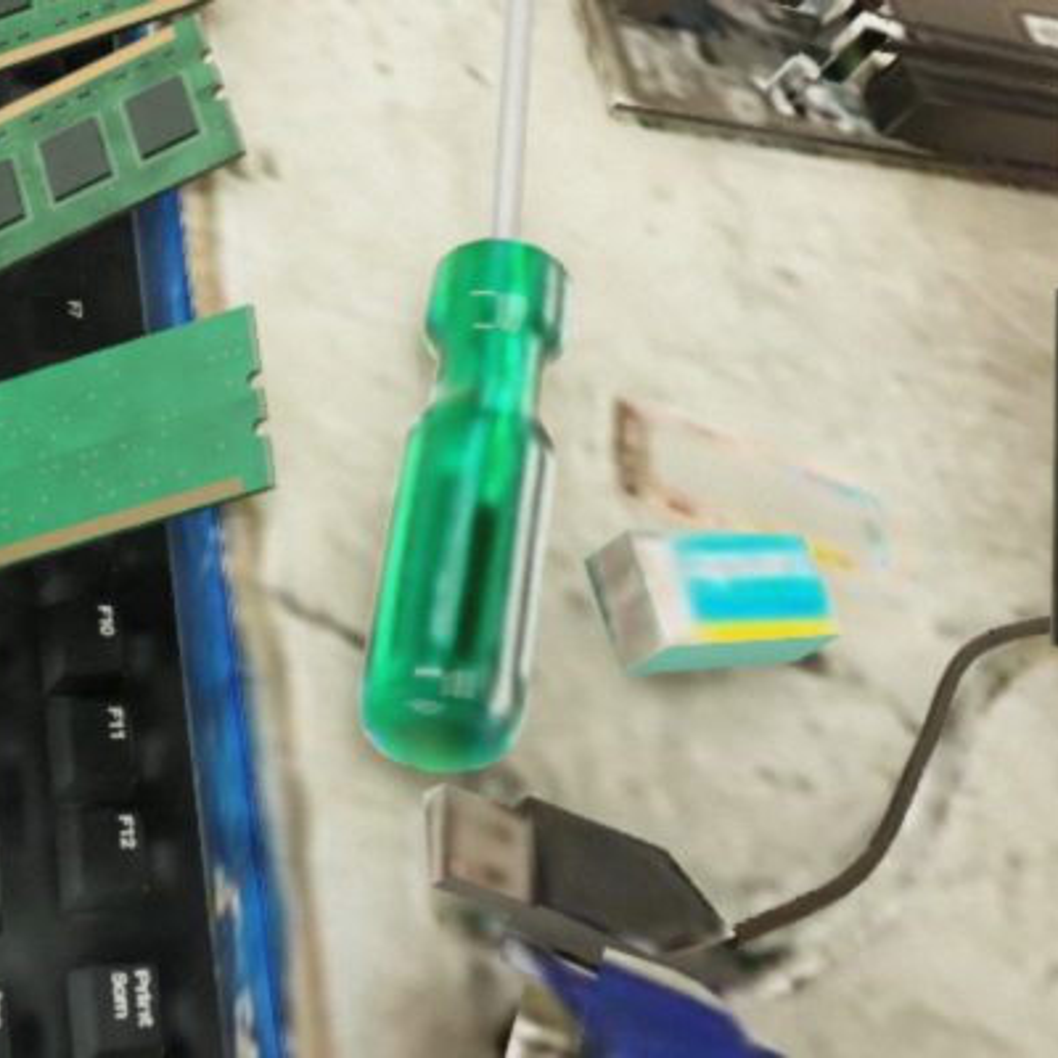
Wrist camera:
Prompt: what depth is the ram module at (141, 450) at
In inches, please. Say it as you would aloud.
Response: Eleven inches

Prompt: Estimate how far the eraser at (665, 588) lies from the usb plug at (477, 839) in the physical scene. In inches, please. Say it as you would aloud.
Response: Two inches

